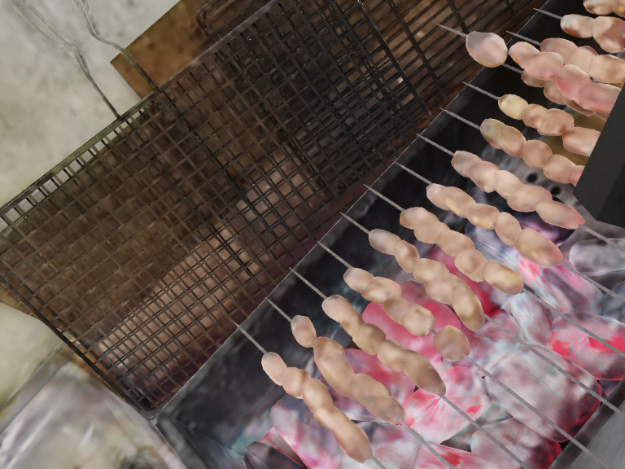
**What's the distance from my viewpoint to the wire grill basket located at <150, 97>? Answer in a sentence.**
The depth is 0.609 m.

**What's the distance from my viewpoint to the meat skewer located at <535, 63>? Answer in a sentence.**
The depth is 0.352 m.

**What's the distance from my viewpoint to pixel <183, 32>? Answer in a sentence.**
The depth is 0.701 m.

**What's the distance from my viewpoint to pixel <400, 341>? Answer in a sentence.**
The depth is 0.446 m.

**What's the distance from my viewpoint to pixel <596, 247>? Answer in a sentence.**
The depth is 0.451 m.

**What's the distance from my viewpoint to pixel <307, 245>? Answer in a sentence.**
The depth is 0.747 m.

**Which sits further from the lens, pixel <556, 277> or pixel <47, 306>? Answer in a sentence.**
That's pixel <47, 306>.

